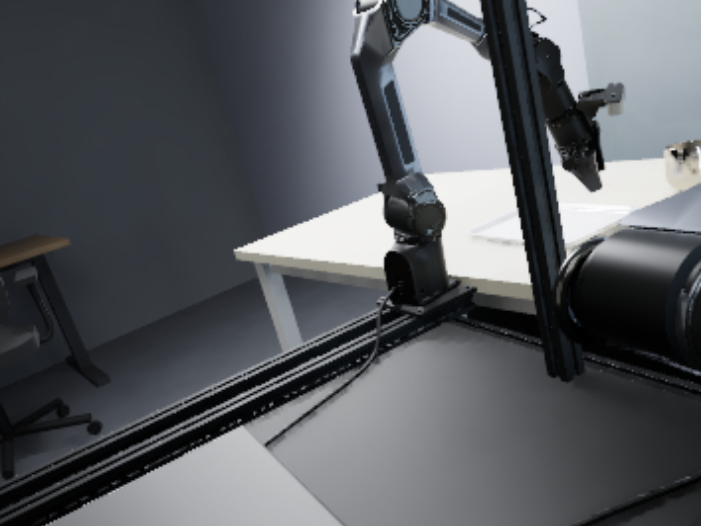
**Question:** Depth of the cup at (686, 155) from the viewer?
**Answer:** 104.6 cm

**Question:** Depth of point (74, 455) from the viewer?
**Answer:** 78.1 cm

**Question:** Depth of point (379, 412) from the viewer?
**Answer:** 71.8 cm

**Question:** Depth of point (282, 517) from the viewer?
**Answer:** 46.8 cm

